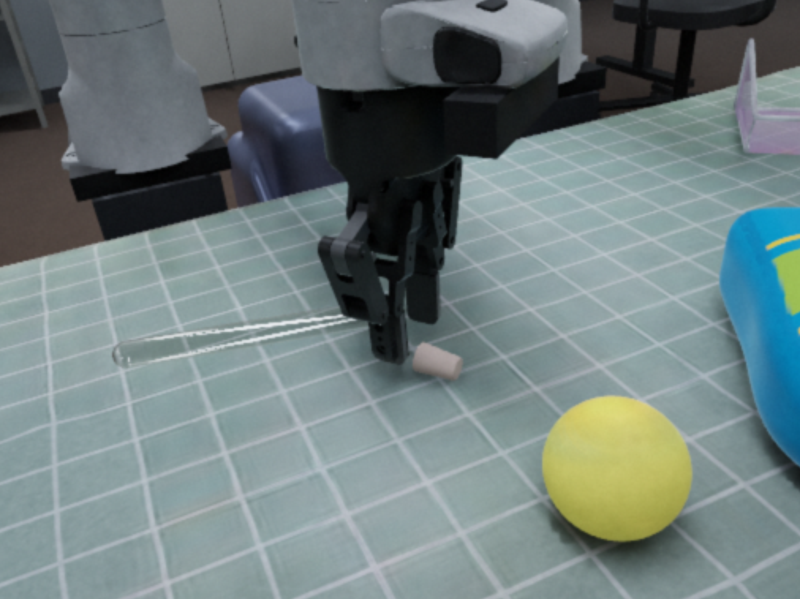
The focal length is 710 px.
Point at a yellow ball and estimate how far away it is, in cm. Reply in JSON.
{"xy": [585, 455], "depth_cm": 31.2}
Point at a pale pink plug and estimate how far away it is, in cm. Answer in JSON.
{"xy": [441, 362], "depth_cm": 44.7}
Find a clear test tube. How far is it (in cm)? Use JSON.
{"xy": [324, 316], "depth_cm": 49.8}
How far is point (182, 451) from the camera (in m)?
0.421
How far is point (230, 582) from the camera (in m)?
0.341
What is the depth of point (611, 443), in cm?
30.9
